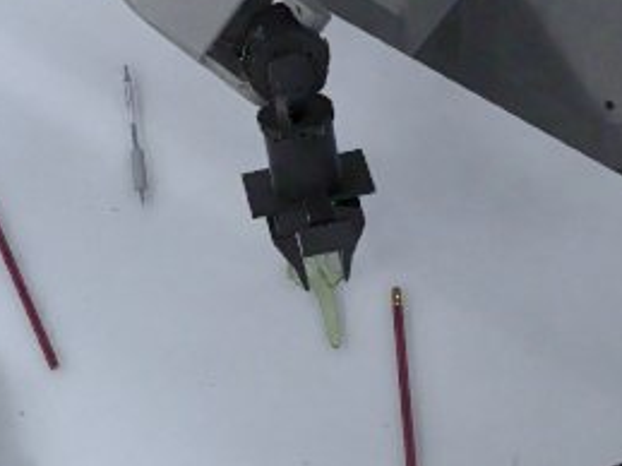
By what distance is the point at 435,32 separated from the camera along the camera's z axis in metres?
2.580

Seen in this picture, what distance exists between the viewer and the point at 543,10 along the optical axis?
2681 mm

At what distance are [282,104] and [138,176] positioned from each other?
257 mm

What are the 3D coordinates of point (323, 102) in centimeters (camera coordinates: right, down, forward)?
(1.0, -10.5, 209.8)

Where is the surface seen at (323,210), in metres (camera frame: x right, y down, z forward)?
(0.009, -0.018, 2.055)

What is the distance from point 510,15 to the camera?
2.702m

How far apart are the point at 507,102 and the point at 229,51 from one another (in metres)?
0.770

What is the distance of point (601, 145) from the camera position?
275.5 centimetres

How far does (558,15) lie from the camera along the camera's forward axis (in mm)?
2687

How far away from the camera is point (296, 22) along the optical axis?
2042mm

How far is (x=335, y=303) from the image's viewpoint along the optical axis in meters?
2.207

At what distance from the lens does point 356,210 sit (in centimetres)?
211.2

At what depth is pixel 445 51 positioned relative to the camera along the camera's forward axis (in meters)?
2.646

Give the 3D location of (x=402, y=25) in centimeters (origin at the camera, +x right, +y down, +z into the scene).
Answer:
(8.4, -19.1, 240.7)
